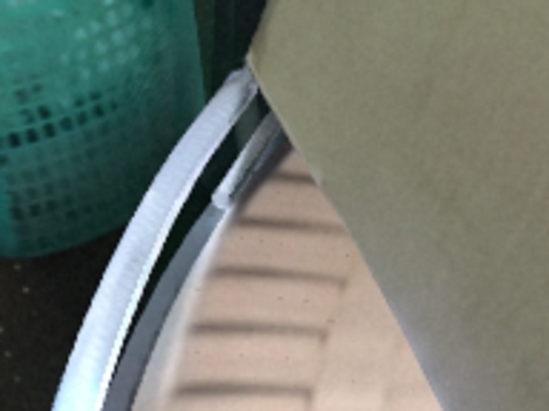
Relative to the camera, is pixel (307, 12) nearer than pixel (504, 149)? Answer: nope
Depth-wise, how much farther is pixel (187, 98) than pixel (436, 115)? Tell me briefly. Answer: Pixel (187, 98) is farther by 95.6 centimeters.
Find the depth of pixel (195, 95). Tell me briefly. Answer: Close to 135.5 centimeters.
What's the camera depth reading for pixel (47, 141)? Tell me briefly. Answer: That's 110.1 centimeters.
